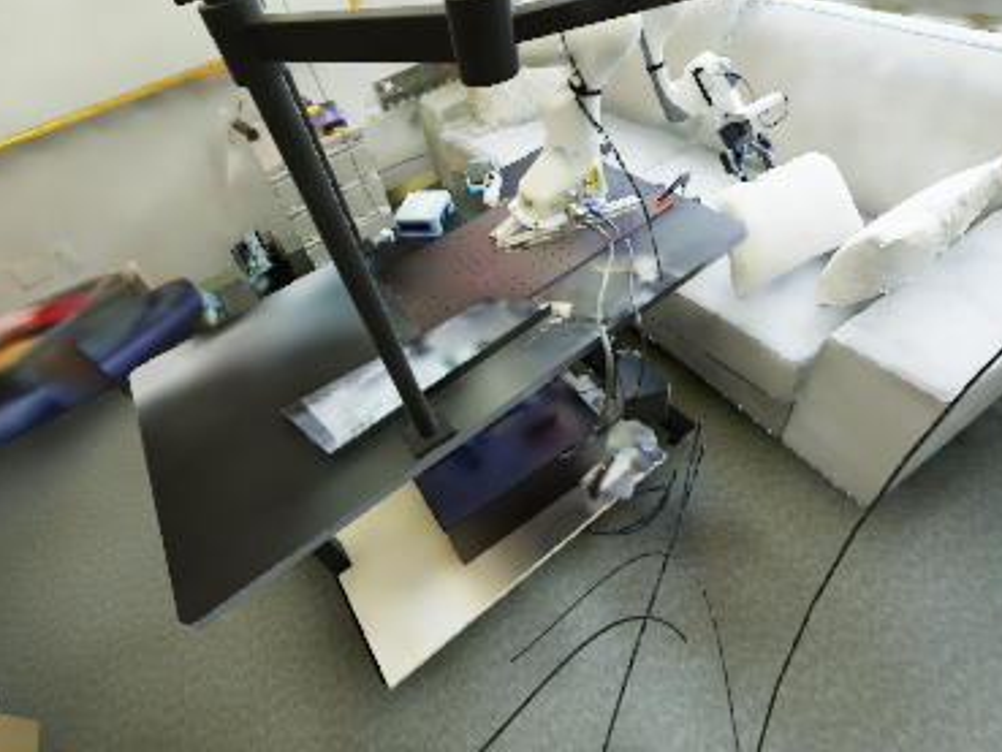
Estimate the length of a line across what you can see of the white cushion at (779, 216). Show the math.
True size ≈ 24.5 cm
Edges: (760, 174), (801, 262)
Apparent size = √((801 − 760)² + (262 − 174)²) = 97 px
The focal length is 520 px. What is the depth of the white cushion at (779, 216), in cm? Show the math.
Depth = focal length × true size / apparent size = 520 × 24.5 / 97 = 131.3 cm
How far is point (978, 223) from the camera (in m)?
1.300
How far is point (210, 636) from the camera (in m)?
1.425
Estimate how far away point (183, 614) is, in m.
0.726
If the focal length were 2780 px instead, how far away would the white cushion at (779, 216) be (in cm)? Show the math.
Depth = focal length × true size / apparent size = 2780 × 24.5 / 97 = 702.2 cm
